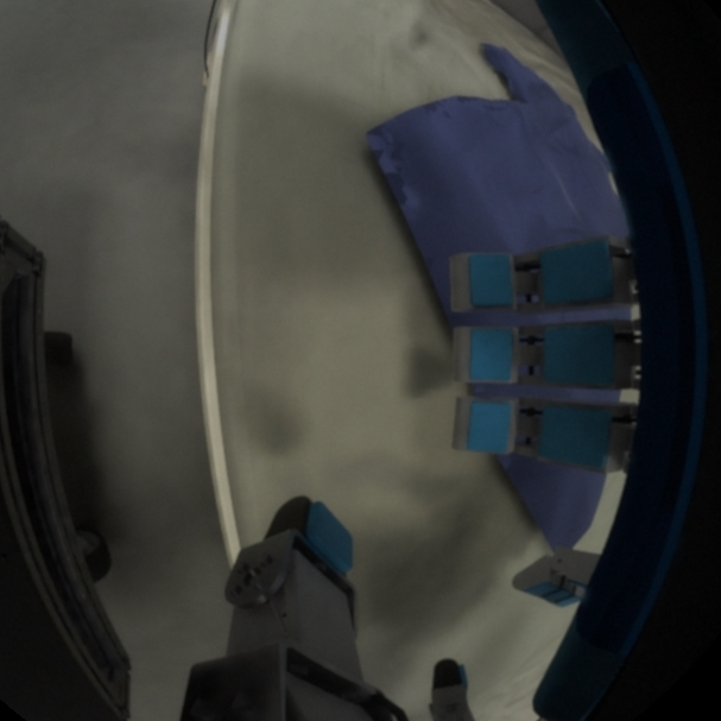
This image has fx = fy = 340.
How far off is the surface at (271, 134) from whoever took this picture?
roughly 154 mm

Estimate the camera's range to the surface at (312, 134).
roughly 167 mm

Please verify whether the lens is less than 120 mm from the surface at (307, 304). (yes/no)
no

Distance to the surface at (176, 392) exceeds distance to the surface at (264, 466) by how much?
roughly 349 mm

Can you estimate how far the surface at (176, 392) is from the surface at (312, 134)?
roughly 475 mm

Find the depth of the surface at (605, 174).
roughly 370 mm

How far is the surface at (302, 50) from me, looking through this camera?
roughly 162 mm

